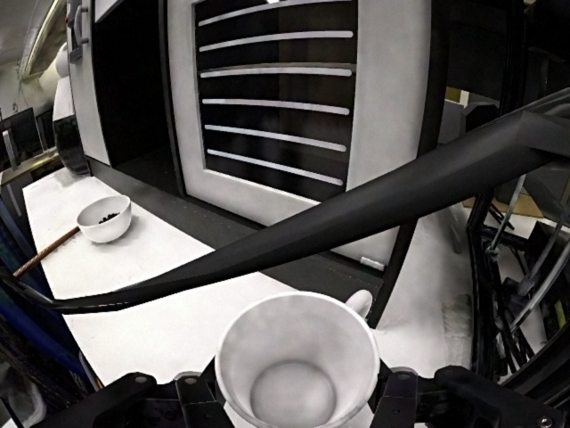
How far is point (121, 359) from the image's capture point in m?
0.206

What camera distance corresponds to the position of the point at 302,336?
142mm

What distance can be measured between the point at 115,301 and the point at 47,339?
968mm

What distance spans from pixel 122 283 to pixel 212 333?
6.52 inches

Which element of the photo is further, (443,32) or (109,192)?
(109,192)

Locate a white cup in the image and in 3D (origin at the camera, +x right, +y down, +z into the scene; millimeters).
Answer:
(271, 350), at (-9, 88, 146)

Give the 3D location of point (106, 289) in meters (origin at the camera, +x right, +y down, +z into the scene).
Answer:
(-0.258, 0.109, 0.291)

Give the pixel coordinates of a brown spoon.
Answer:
(31, 264)

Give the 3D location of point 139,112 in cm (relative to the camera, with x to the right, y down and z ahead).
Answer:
(-34.8, -24.1, 50.2)

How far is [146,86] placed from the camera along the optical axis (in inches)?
19.31

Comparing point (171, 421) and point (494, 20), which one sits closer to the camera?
point (171, 421)

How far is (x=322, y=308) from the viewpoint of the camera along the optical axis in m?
0.123

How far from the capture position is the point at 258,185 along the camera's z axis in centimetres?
27.1

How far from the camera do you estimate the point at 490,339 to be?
0.607ft

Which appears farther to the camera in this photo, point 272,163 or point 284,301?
point 272,163

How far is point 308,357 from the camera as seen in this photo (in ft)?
0.509

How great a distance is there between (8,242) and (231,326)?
0.768 meters

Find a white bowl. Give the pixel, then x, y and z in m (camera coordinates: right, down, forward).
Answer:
[86, 219], at (-0.389, 0.011, 0.391)

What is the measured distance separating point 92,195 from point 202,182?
0.471 meters

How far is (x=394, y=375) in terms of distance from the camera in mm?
78
